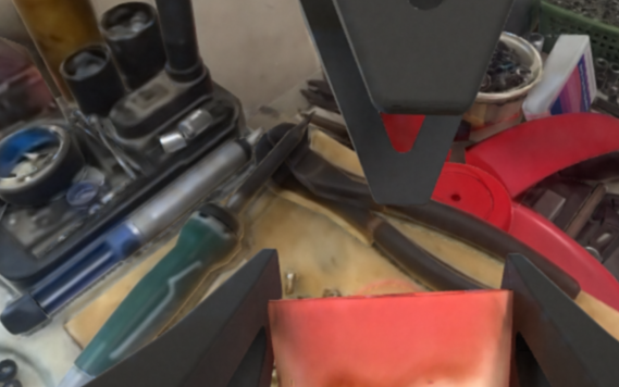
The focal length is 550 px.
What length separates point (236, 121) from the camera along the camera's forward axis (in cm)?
39.0

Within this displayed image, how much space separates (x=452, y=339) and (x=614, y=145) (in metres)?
0.482

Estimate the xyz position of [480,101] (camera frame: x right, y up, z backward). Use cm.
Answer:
(17.6, 9.4, -53.9)

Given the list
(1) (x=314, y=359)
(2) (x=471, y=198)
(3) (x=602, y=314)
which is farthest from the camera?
(2) (x=471, y=198)

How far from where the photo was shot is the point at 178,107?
0.384 metres

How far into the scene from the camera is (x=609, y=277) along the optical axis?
414 millimetres

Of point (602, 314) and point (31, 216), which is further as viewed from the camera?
point (31, 216)

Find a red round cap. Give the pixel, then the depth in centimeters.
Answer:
(372, 333), 8.5 centimeters

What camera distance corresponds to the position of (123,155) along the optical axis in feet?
1.232

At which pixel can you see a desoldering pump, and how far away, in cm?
[88,266], 33.0 cm

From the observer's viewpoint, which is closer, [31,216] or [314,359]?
[314,359]

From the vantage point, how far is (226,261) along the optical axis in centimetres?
31.5

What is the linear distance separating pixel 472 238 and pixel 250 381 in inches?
9.14

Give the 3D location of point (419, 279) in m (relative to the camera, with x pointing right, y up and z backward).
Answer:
(0.062, -0.048, -0.305)

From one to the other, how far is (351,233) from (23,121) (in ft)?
0.773

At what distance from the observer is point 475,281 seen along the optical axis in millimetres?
305

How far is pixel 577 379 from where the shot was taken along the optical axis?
0.068 meters

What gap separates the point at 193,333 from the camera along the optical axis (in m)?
0.079

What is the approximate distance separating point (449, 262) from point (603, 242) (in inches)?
10.06
